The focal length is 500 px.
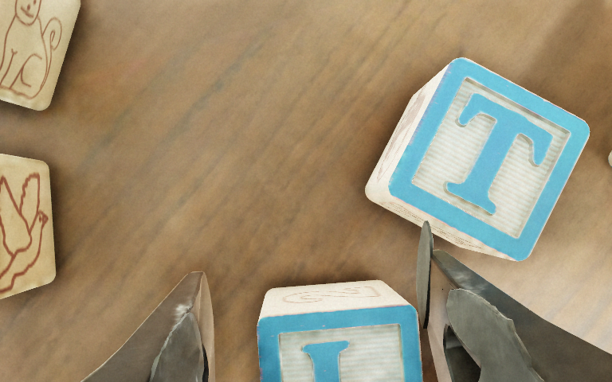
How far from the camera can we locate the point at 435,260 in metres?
0.089

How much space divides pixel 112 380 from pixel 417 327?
56 mm

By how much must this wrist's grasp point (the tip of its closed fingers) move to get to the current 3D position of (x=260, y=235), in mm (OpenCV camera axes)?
(-14, -8, 23)

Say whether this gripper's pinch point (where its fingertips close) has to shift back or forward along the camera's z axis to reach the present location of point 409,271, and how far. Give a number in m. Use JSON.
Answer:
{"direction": "forward", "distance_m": 0.023}

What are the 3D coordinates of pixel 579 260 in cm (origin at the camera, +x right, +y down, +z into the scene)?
(6.9, 1.7, 12.5)

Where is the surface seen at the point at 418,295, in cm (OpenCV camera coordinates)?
(2.3, 2.2, 10.3)

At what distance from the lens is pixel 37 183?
0.375 feet

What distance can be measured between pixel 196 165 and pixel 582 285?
101mm

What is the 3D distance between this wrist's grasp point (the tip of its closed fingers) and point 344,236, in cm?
2.6

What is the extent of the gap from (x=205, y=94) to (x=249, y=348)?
6.3cm

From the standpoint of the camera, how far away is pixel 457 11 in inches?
4.96

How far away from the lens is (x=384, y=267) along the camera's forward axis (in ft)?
0.406

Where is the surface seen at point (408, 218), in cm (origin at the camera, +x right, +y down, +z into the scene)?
(2.4, 0.7, 11.8)

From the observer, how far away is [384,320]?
0.093m

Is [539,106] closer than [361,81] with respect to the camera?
Yes

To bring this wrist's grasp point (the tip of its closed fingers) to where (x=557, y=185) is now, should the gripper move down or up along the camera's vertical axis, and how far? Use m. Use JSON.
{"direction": "up", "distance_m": 0.020}

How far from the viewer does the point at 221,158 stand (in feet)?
0.404

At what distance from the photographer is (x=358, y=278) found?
123 mm

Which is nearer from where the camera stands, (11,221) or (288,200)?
(11,221)

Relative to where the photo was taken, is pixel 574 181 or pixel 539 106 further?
pixel 574 181

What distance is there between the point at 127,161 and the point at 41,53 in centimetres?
3.0

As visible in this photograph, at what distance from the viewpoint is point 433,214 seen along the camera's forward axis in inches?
3.68

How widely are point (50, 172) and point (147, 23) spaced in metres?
0.043

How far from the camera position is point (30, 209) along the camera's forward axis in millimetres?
111
